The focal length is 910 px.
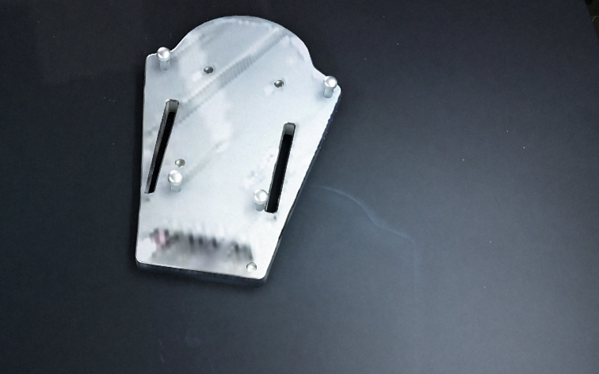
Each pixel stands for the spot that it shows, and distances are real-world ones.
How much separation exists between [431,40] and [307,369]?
37.5 centimetres

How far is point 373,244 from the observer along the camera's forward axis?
81.9 centimetres

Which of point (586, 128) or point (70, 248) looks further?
point (586, 128)

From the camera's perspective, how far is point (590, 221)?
0.848 meters

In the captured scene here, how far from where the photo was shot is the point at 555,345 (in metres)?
0.786

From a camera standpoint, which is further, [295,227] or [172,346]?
[295,227]

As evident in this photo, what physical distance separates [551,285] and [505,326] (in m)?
0.062

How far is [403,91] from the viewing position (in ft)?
2.958

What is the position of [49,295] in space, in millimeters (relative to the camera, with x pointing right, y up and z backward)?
(-213, -92, -773)

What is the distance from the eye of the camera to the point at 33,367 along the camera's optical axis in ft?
2.436

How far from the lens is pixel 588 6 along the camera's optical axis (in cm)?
101.3

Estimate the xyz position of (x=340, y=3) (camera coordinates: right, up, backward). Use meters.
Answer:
(0.043, 0.192, -0.948)

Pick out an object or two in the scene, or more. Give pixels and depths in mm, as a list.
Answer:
- metal mounting plate (262, 78): 870 mm

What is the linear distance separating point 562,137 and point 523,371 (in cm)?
24.7

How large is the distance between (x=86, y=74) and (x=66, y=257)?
0.193 metres

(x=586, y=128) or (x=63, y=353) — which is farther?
(x=586, y=128)

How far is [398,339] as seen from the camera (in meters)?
0.778

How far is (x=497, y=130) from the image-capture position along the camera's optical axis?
888 mm
